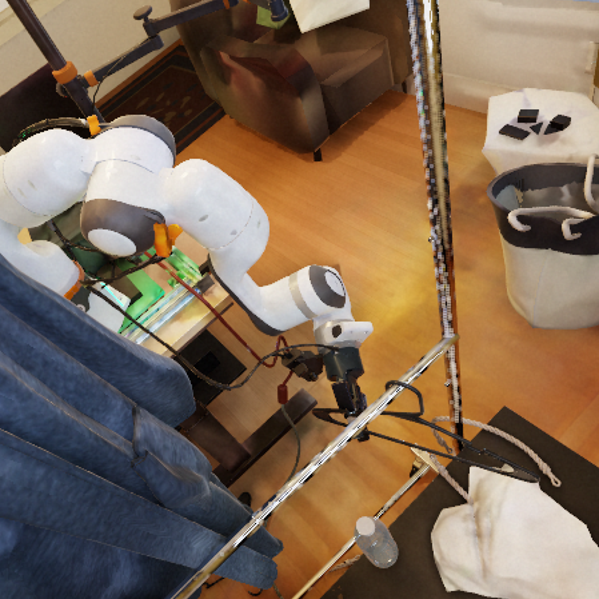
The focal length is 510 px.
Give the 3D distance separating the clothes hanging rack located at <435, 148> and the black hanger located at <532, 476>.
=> About 0.565 metres.
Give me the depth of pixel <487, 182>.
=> It's about 2.156 metres away.
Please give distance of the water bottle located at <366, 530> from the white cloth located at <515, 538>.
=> Roughly 0.282 metres.
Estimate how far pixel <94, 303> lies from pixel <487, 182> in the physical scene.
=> ~1.698 metres
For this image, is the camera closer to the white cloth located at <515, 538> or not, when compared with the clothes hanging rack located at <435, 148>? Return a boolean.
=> False
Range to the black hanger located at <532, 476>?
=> 0.802 metres.
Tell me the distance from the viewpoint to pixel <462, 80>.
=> The camera is 2.392 metres from pixel <462, 80>.
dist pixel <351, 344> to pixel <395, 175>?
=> That's roughly 1.526 metres.
